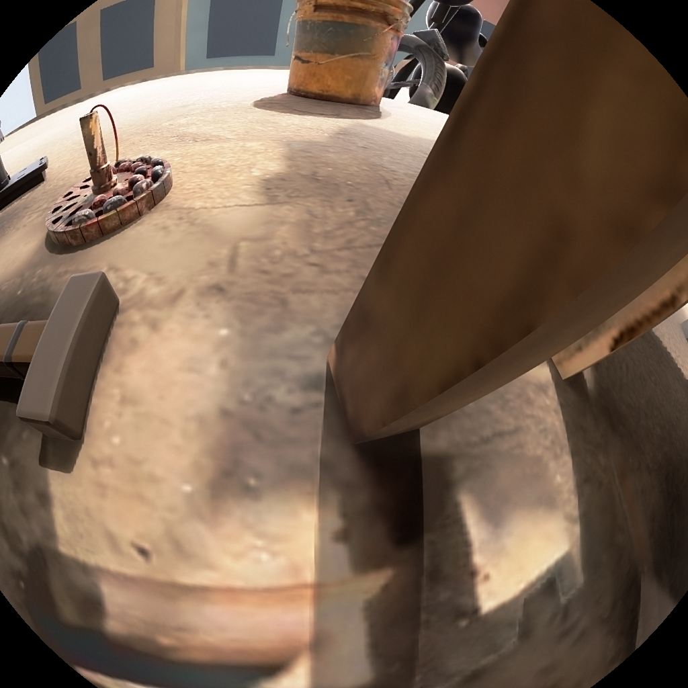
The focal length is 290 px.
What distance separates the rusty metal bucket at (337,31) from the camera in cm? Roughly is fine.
35 centimeters
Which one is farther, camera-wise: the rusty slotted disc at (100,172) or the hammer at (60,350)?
the rusty slotted disc
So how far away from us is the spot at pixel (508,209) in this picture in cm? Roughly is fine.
4 centimeters
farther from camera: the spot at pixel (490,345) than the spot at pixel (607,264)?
yep
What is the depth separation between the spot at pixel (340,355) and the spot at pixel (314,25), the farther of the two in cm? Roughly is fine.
23 centimeters
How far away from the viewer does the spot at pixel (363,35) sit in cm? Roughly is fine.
35 centimeters
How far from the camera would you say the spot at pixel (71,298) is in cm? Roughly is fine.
9 centimeters
